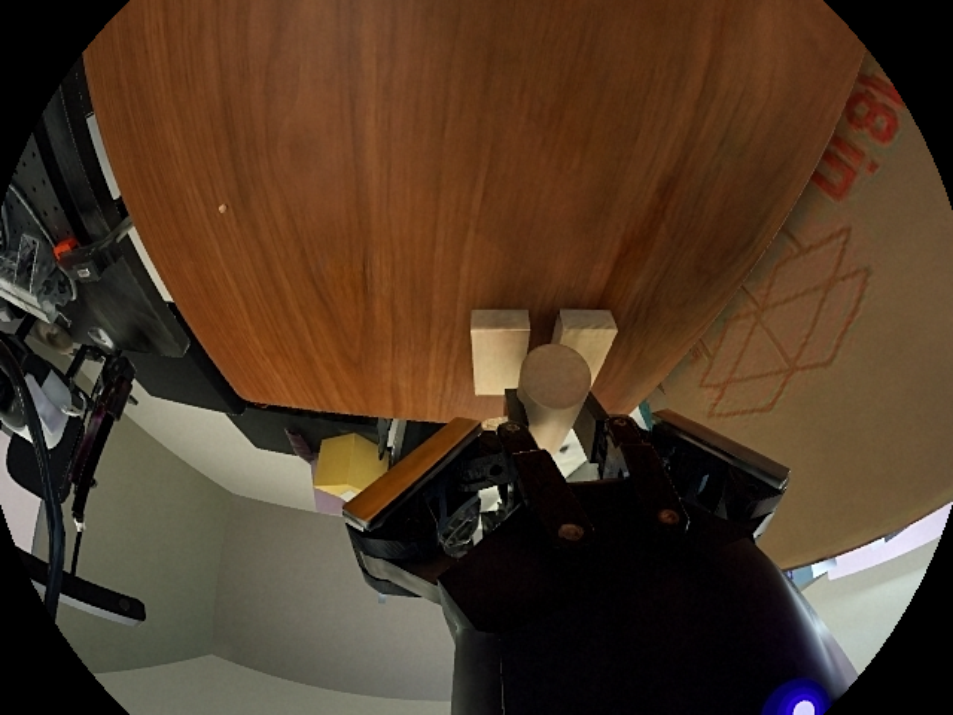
lateral and vertical end effector move to the wooden block at pixel (489, 344):
left by 3 cm, up by 3 cm
